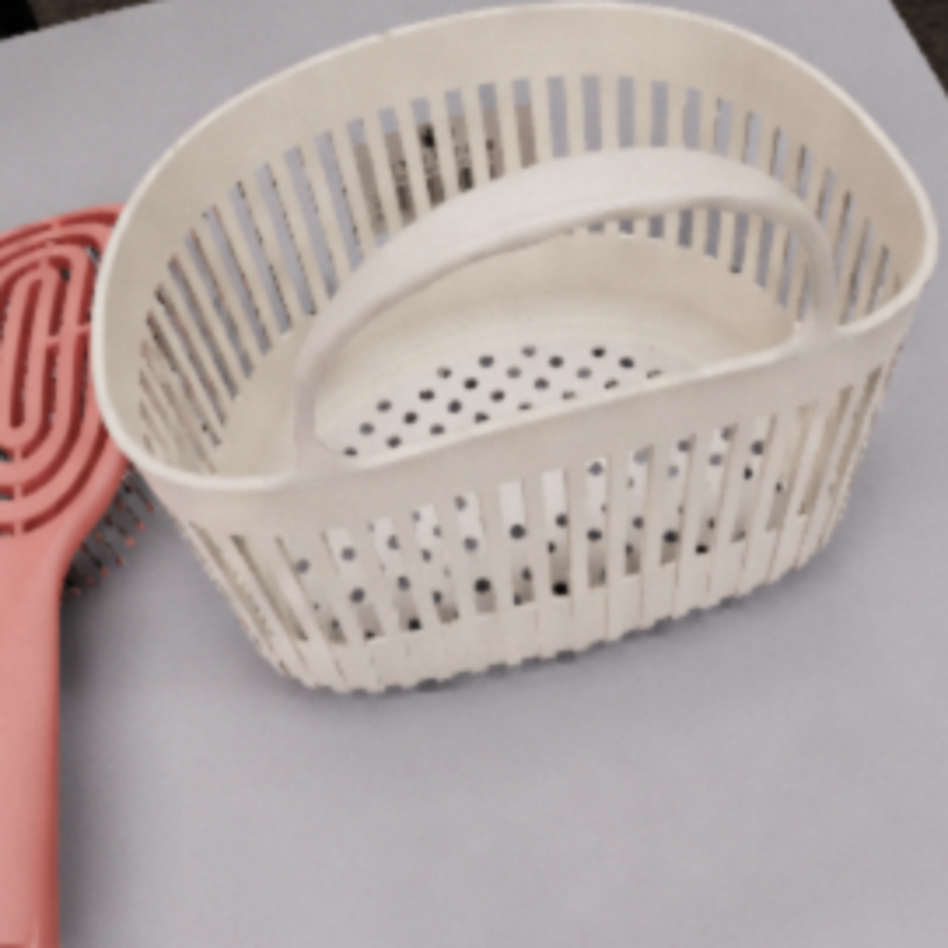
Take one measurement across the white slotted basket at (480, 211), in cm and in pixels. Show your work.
Physical size ≈ 14.3 cm
Opposite edges: (419, 21), (623, 633)
Apparent size = √((623 − 419)² + (633 − 21)²) = 645 px
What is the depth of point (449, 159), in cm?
28.7
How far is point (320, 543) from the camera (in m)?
0.22
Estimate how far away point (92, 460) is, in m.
0.30
